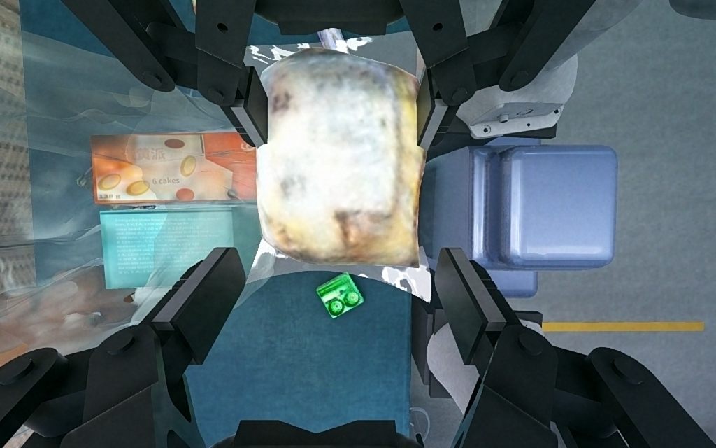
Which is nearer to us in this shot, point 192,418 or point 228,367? That would be point 192,418.
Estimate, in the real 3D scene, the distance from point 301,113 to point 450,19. Around 0.073 meters.
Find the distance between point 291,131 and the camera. The camera is 0.113 meters from point 291,131.
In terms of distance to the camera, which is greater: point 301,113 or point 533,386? Point 301,113 is deeper.
